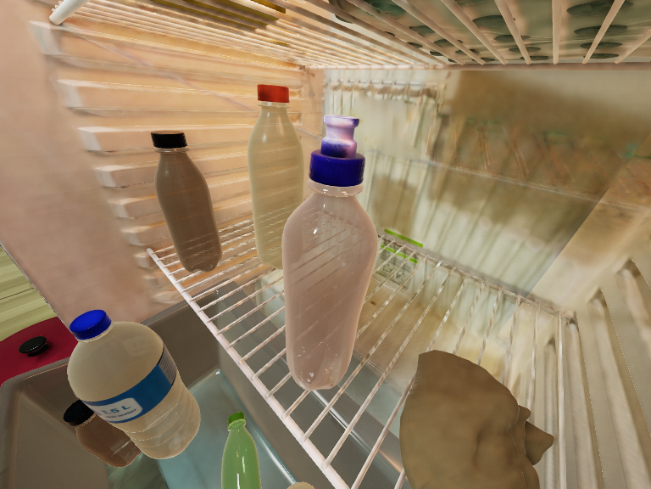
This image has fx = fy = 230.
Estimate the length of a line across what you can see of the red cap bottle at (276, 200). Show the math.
Real span ≈ 19.7 cm
Opposite edges: (276, 102), (276, 269)
Apparent span = 269 - 102 = 167 px
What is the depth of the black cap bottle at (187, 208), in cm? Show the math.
Real span ≈ 15.1 cm
Opposite edges: (167, 148), (208, 271)
Apparent span = √((208 - 167)² + (271 - 148)²) = 130 px
Depth = focal length · real span / apparent span = 230 · 15.1 / 130 = 26.7 cm
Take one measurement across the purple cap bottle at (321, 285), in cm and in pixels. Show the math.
Real span ≈ 5.1 cm
Opposite edges: (283, 282), (366, 290)
Apparent span = √((366 - 283)² + (290 - 282)²) = 83 px
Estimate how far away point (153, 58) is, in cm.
26.8
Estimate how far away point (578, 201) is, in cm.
28.7
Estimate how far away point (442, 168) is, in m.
0.371
